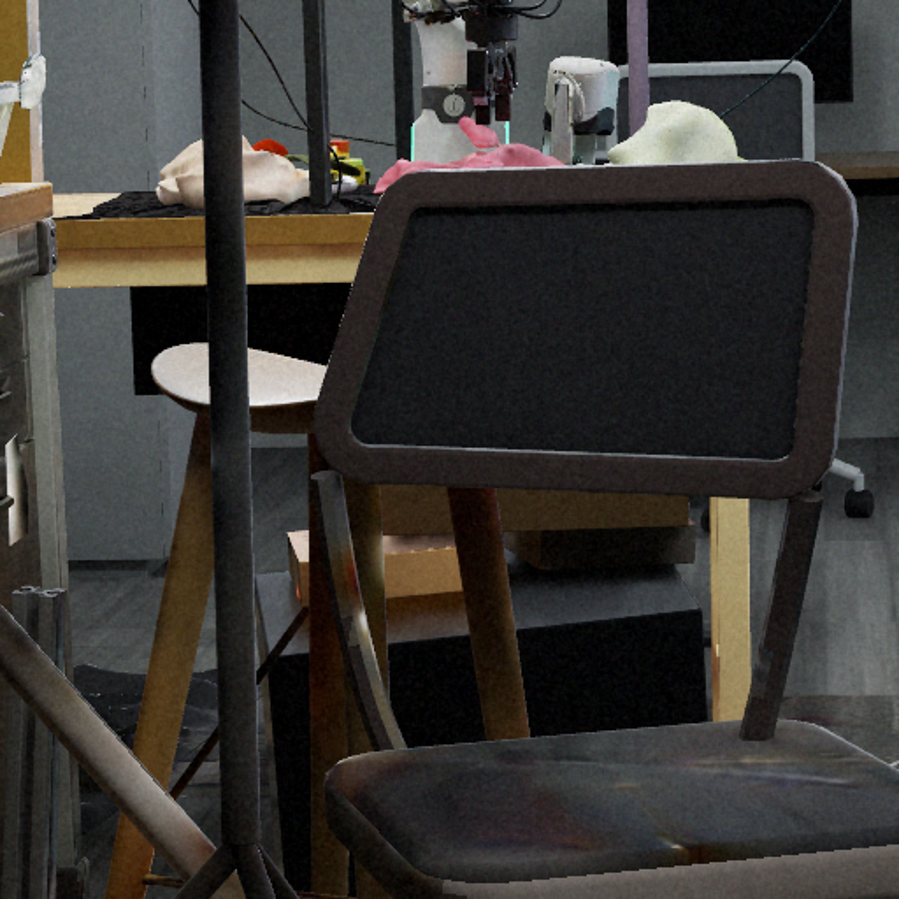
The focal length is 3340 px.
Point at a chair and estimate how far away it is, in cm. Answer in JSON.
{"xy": [499, 345], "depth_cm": 298.0}
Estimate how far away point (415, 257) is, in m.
2.995
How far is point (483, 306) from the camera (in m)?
2.980
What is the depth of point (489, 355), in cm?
298.4
